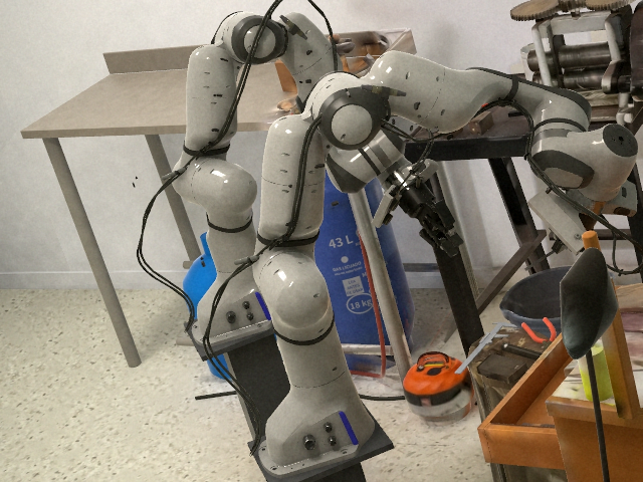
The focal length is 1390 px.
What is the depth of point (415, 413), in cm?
381.3
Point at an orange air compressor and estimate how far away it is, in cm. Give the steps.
Position in the image: (454, 395)
Endpoints: (429, 351), (447, 424)
Size in the image = sqrt((447 - 429)**2 + (424 - 351)**2) = 75 px
Real size ~ 20.6 cm
Distance from the camera = focal length * real size / size in the image = 1390 * 20.6 / 75 = 381.8 cm
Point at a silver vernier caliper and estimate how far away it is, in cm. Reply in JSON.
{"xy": [487, 340], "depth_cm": 334.4}
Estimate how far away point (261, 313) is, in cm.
309.4
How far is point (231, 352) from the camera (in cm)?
311.7
